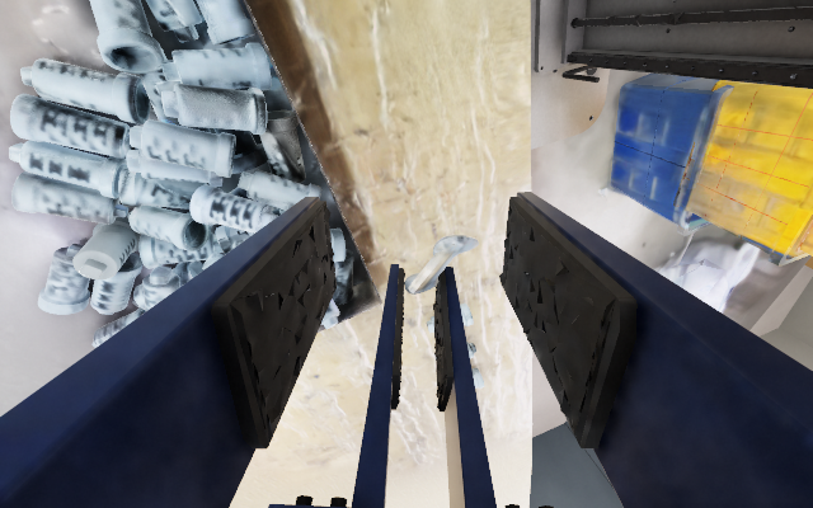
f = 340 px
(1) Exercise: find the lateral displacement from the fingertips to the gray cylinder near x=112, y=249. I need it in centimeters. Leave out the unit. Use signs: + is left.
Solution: +12.6
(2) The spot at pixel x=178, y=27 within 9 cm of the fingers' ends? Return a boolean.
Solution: False
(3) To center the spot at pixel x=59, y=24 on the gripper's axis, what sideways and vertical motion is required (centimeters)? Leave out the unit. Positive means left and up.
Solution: +12.7, +6.0
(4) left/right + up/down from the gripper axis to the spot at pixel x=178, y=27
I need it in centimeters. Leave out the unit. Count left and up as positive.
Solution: +8.5, +5.9
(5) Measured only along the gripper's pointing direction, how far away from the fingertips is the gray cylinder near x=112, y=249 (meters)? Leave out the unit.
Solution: 0.043
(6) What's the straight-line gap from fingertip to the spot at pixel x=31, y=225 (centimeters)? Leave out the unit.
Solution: 17.8
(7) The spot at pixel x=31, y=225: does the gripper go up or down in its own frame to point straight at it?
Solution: down
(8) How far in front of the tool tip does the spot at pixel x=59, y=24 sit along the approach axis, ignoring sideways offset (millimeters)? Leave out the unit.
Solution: 56
